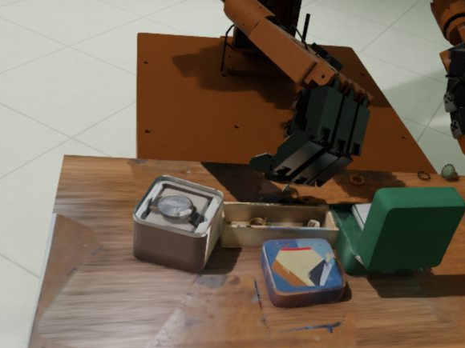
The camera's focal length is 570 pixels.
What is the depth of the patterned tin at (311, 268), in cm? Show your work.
Real size ≈ 9.4 cm
Endpoints: (263, 275), (339, 265)
Size in the image = √((339 − 263)² + (275 − 265)²) = 77 px
Depth = focal length × real size / size in the image = 570 × 9.4 / 77 = 69.6 cm
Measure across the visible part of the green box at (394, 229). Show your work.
Real size ≈ 15.2 cm
Endpoints: (338, 233), (457, 226)
Size in the image = √((457 − 338)² + (233 − 226)²) = 119 px
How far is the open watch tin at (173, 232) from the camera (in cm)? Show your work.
Real size ≈ 10.9 cm
Endpoints: (165, 266), (187, 180)
Size in the image = √((187 − 165)² + (266 − 180)²) = 89 px
Depth = focal length × real size / size in the image = 570 × 10.9 / 89 = 69.8 cm
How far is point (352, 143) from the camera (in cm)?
73.6
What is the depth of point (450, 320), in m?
0.685
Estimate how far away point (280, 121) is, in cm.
119.0
